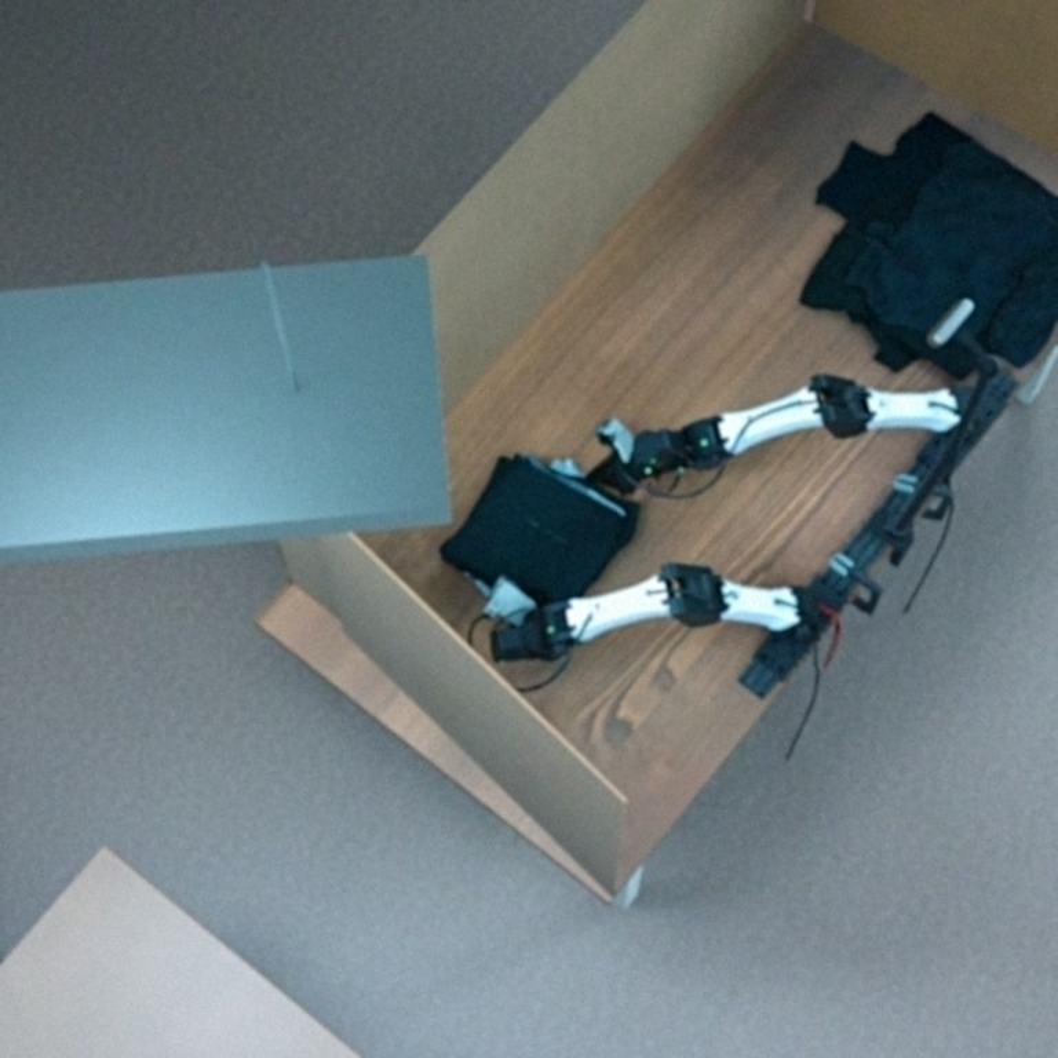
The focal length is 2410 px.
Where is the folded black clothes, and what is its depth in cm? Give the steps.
Pixel: (525, 521)
Opposite edges: (474, 504), (607, 565)
Size in pixels = sqrt((607 - 474)**2 + (565 - 504)**2) = 146 px
Physical size ~ 27.1 cm
Distance from the camera = focal length * physical size / size in pixels = 2410 * 27.1 / 146 = 447.3 cm
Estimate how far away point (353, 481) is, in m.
2.399
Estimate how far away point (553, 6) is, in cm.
573.2
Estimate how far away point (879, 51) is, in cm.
481.5
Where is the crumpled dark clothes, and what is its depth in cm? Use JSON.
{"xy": [864, 203], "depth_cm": 472.0}
